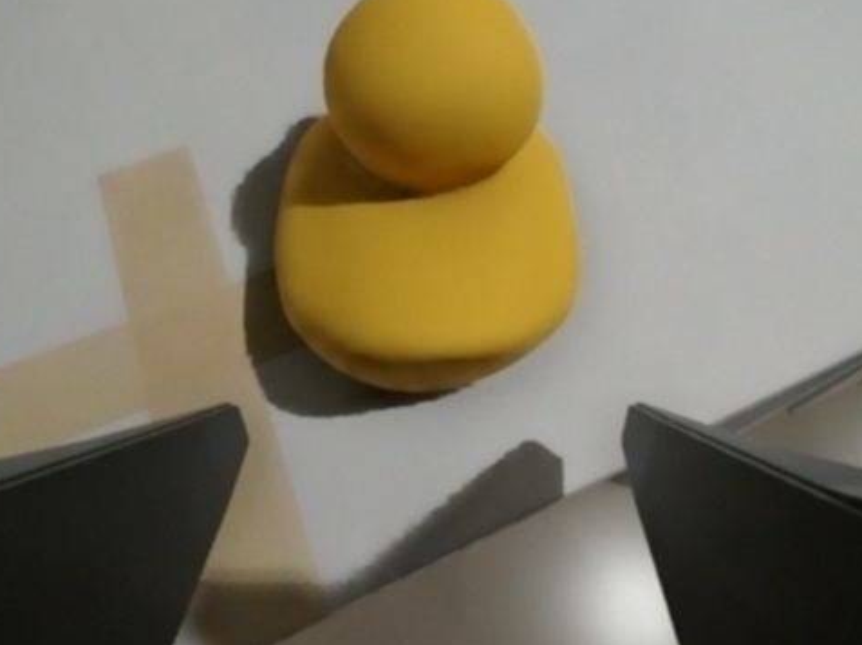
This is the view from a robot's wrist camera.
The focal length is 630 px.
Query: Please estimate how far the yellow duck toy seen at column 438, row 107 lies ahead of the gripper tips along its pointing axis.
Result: Estimated 2.6cm.
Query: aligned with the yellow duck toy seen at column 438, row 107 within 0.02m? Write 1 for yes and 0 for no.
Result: 0
